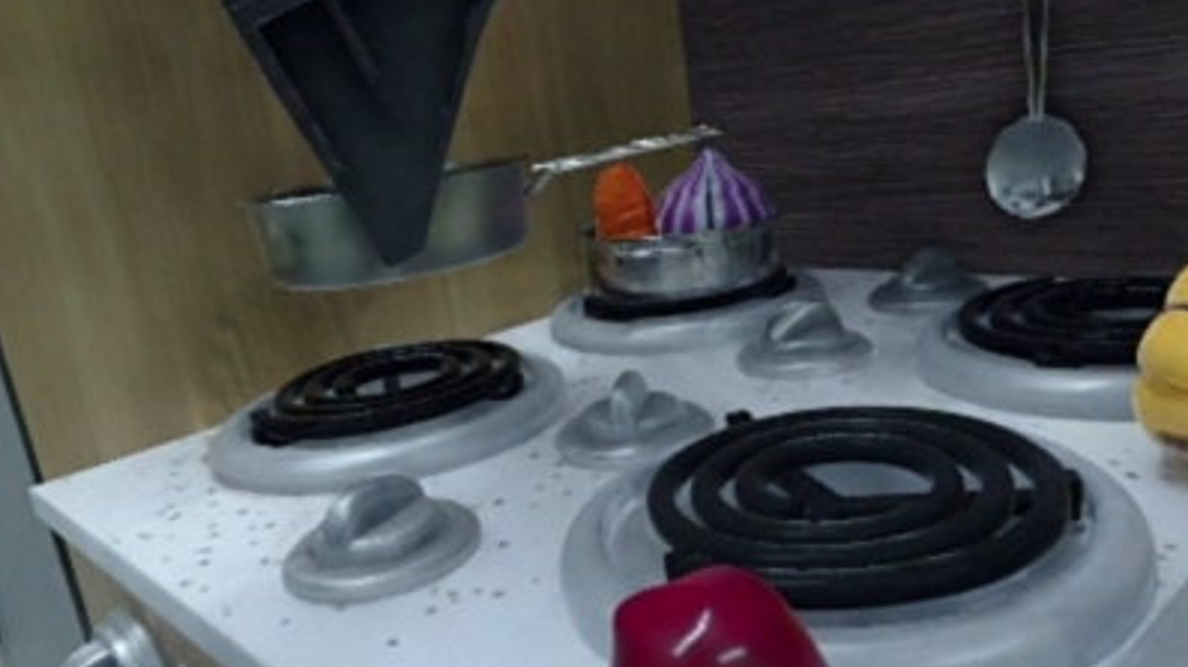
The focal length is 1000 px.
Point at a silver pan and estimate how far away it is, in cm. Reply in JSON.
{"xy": [321, 231], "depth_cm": 29.5}
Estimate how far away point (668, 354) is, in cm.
42.3
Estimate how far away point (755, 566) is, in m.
0.202
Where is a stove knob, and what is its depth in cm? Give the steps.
Location: (390, 512)
Edges: (311, 540), (433, 499)
Size in pixels = √((433 − 311)² + (540 − 499)²) = 129 px
Actual size ≈ 3.3 cm
Distance = focal length × actual size / size in pixels = 1000 × 3.3 / 129 = 25.6 cm
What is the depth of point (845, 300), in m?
0.469
